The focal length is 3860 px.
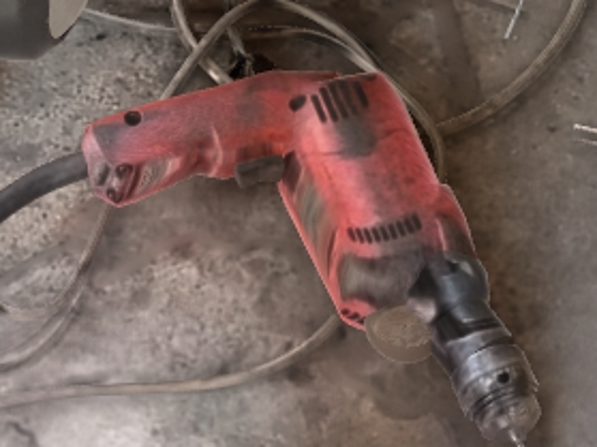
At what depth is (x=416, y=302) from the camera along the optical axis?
6.970ft

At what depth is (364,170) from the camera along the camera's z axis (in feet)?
7.053

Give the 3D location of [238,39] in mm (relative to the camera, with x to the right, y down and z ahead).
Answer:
(-35, -108, 2266)

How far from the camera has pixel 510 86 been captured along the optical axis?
88.58 inches

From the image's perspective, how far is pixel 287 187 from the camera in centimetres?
217.1

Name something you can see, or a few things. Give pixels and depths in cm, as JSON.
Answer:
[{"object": "red electric drill", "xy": [328, 167], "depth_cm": 215.1}]

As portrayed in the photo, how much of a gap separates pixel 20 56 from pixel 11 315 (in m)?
0.411

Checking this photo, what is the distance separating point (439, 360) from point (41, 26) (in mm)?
457

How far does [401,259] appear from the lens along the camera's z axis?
2123 mm

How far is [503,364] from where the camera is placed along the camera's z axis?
2.112 meters

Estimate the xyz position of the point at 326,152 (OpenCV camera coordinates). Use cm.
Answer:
(1.6, -3.9, 215.6)

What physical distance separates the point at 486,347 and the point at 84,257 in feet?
0.803

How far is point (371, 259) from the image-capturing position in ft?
6.966

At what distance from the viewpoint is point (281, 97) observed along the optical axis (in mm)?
2181

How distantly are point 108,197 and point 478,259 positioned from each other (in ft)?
0.691
